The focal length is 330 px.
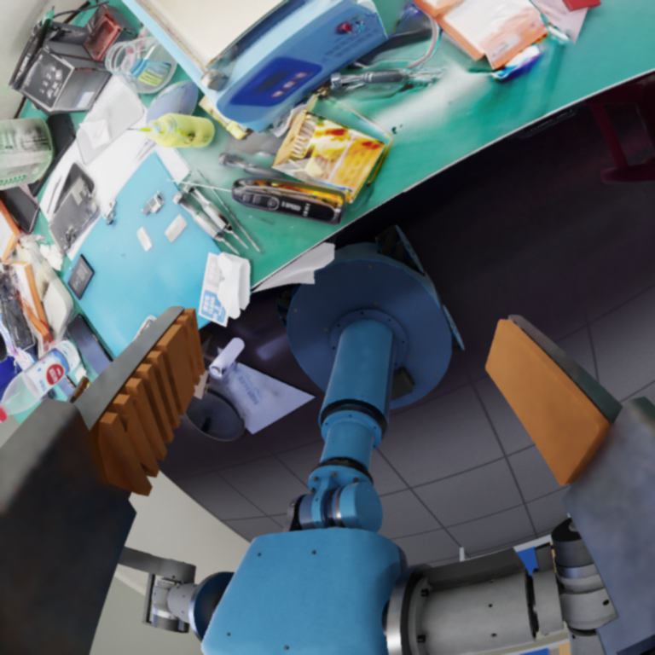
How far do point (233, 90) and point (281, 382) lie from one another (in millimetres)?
1419

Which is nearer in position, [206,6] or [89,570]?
[89,570]

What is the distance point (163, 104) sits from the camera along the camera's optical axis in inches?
10.40

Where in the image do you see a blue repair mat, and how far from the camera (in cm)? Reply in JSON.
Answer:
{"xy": [113, 304], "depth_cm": 45.8}

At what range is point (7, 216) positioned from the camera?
37.7 centimetres

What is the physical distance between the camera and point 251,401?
1.654 metres

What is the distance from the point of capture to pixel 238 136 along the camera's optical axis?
304 mm

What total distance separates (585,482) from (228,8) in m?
0.328

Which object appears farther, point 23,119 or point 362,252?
point 362,252

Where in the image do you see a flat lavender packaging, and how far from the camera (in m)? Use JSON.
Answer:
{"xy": [262, 408], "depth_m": 1.661}

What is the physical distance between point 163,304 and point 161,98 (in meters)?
0.280

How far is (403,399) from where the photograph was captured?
1.132m

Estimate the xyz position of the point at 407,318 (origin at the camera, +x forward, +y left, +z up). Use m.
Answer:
(0.988, -0.244, 0.027)

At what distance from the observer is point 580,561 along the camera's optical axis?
0.184 meters

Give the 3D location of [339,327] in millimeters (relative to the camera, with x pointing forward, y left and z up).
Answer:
(1036, -39, 1)

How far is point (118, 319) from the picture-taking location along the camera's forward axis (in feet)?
1.540

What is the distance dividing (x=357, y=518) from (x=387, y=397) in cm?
35.0

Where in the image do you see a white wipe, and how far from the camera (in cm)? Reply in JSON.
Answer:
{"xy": [235, 292], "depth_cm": 38.6}

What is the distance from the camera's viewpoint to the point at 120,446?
0.036m

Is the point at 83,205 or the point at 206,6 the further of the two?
the point at 83,205
